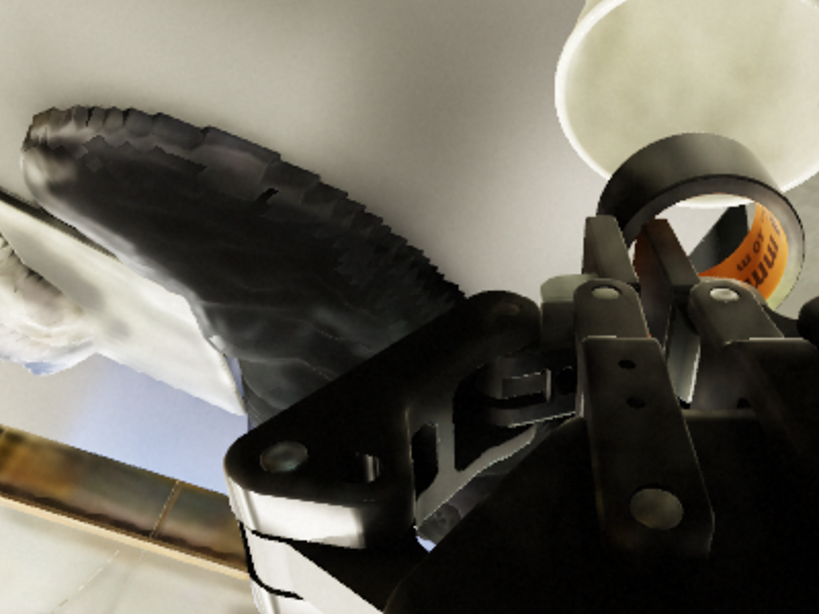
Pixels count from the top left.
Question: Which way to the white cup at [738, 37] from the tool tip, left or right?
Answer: Right.

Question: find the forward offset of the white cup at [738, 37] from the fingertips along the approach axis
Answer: 11.4 cm.

